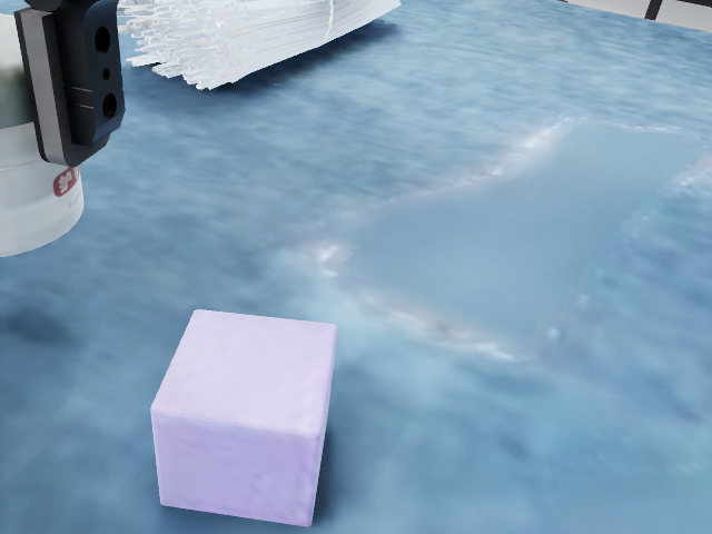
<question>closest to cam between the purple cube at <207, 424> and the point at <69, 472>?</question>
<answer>purple cube at <207, 424></answer>
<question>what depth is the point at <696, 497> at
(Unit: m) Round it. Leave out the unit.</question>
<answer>0.17</answer>
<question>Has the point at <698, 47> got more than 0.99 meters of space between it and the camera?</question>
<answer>No</answer>
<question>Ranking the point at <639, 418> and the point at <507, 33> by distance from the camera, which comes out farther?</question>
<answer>point at <507, 33></answer>
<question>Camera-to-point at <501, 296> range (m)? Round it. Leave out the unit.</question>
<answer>0.24</answer>
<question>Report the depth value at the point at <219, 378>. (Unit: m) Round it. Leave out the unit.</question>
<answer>0.14</answer>
